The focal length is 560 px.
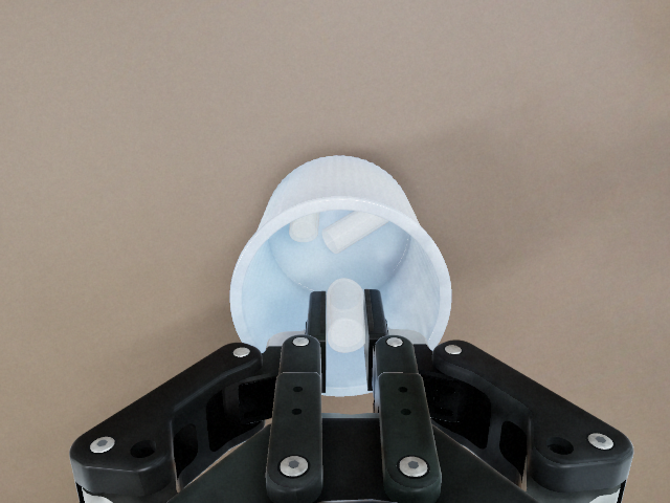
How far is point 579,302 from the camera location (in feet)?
1.106

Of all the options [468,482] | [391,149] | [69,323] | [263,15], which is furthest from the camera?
[69,323]

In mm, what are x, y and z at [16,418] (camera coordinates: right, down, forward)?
(-210, 110, 368)

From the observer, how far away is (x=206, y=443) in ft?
0.509

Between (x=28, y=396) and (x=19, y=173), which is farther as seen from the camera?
(x=28, y=396)

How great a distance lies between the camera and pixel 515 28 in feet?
0.918

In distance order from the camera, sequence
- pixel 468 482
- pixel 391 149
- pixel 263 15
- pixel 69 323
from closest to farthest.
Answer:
pixel 468 482 < pixel 263 15 < pixel 391 149 < pixel 69 323

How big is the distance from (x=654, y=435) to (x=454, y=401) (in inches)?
11.32

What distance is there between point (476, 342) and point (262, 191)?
0.161 metres

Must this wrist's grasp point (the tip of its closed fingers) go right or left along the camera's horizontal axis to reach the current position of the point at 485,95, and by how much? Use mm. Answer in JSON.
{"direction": "right", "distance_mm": 74}

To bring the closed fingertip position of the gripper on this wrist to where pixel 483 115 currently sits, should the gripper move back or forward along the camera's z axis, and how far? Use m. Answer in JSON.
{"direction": "forward", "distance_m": 0.078}

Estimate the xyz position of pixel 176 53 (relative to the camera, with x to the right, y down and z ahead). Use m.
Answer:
(-0.080, -0.100, 0.284)

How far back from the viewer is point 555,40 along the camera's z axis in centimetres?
28.2

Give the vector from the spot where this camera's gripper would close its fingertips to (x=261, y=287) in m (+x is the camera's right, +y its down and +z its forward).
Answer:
(-0.040, -0.007, 0.056)

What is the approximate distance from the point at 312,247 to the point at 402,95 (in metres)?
0.096

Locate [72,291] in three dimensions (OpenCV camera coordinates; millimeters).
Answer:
(-156, 24, 334)

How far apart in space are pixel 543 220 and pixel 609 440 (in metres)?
0.207

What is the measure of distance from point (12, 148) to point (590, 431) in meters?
0.305

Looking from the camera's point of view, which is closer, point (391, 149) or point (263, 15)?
point (263, 15)

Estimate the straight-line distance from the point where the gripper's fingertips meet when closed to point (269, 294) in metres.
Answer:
0.075

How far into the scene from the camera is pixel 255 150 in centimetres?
30.2

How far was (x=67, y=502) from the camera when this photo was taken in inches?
15.56

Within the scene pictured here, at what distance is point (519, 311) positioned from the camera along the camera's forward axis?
34.0 centimetres

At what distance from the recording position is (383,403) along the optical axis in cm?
13.7

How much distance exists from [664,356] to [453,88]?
0.715ft

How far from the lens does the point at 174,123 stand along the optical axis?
0.297m

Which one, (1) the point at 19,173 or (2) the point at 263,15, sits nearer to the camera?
(2) the point at 263,15
